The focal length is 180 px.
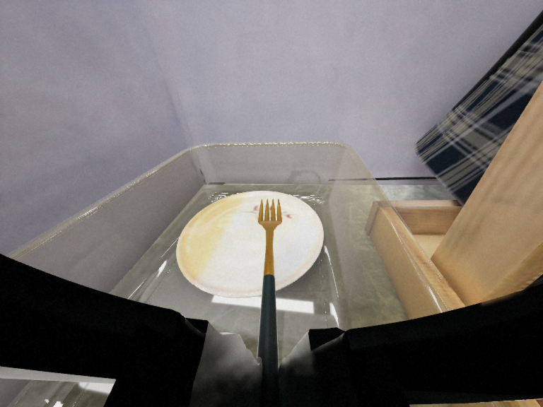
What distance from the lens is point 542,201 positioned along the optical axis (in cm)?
9.1

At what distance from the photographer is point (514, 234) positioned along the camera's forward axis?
0.337 feet

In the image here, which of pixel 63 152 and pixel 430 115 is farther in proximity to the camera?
pixel 430 115

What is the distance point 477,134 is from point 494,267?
0.19 m

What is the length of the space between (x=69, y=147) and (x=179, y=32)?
273 millimetres

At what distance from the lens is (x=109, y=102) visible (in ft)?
0.79

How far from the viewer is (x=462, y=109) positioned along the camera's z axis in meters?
0.24

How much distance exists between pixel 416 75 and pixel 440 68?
3.1 cm

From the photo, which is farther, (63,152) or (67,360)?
(63,152)

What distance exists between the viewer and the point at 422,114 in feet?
1.06

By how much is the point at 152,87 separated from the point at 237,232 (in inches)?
11.46

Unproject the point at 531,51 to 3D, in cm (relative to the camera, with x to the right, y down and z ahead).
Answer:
(27.5, -16.1, 18.7)

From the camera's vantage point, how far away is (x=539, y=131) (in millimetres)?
92

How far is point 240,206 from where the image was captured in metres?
0.32

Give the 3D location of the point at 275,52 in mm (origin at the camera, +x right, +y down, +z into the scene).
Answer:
(7, -263, 309)

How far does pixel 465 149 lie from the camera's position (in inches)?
8.66

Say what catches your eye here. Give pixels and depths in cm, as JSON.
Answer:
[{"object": "fork", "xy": [269, 399], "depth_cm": 5.1}]

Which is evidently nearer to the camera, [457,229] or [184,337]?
[184,337]
